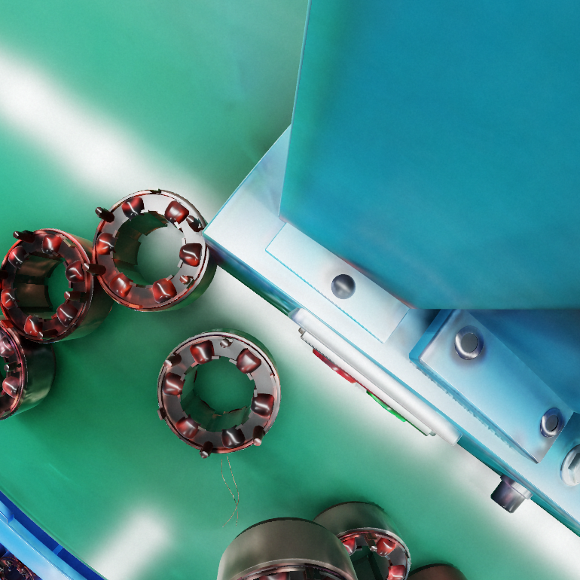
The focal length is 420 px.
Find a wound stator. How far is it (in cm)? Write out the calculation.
Position in the image: (180, 410)
Edge pixels: (158, 404), (279, 378)
Span in the image = √((279 - 158)² + (404 - 378)²) = 124 px
True span ≈ 4.8 cm
Depth = focal length × true span / span in the image = 420 × 4.8 / 124 = 16.3 cm
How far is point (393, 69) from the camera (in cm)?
3.6
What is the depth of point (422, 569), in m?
0.19
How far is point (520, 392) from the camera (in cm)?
11.7
